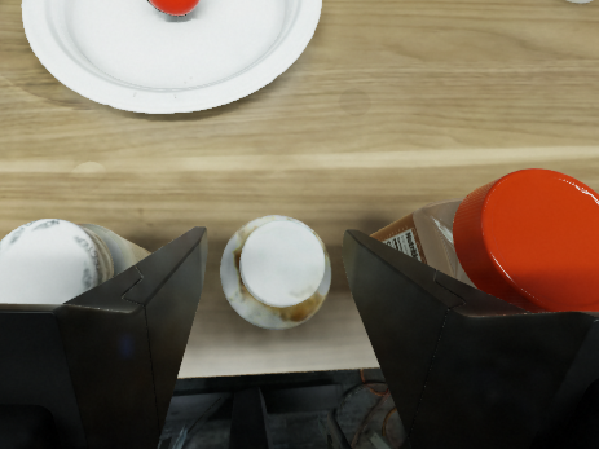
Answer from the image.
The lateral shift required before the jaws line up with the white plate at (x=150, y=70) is 8.2 centimeters left.
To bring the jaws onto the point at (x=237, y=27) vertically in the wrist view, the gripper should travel 8.6 centimeters up.
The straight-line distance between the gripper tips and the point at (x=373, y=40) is 21.0 centimeters.
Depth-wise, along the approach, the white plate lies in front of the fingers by 15.3 centimeters.
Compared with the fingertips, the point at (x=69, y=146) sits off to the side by 13.0 centimeters left.
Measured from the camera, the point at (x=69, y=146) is 21.5 centimeters away.
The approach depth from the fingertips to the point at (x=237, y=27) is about 18.0 centimeters.
